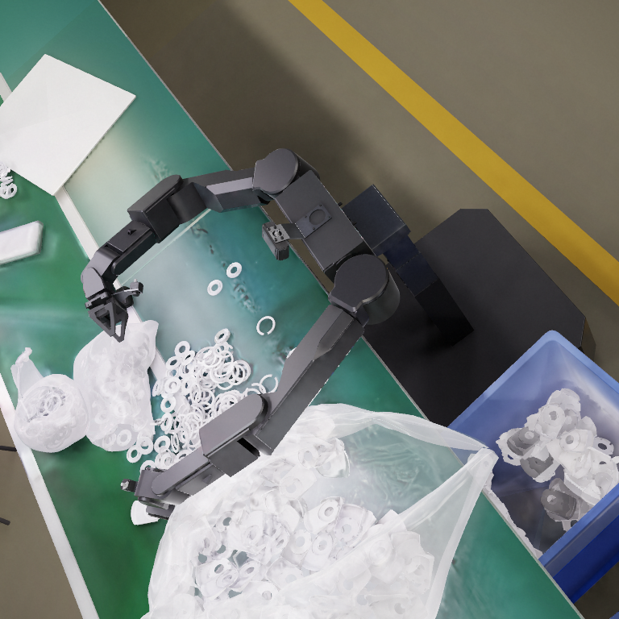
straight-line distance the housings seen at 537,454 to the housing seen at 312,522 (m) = 0.66
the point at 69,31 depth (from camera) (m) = 3.04
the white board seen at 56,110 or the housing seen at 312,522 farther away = white board
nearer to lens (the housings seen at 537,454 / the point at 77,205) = housings seen at 537,454
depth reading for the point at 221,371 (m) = 2.09
